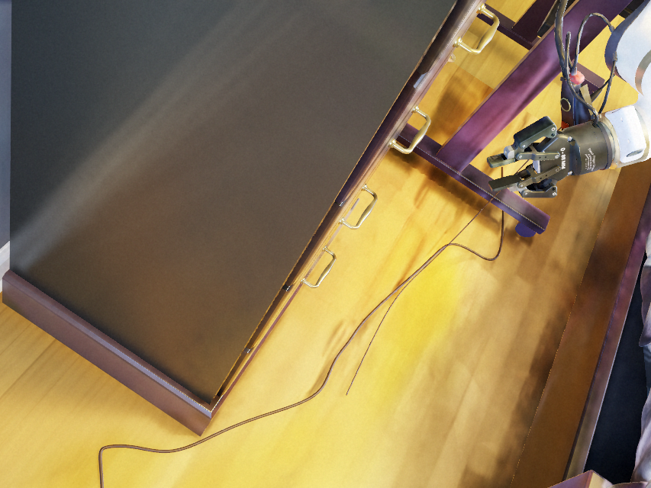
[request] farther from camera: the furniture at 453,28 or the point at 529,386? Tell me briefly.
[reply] The point at 529,386, I'd say.
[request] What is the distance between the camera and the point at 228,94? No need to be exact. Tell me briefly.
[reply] Somewhere near 0.8 metres.
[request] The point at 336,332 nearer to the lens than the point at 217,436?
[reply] Nope
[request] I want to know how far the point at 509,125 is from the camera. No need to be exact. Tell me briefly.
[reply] It's about 2.3 metres away.
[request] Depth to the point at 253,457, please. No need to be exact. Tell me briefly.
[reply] Somewhere near 1.4 metres.
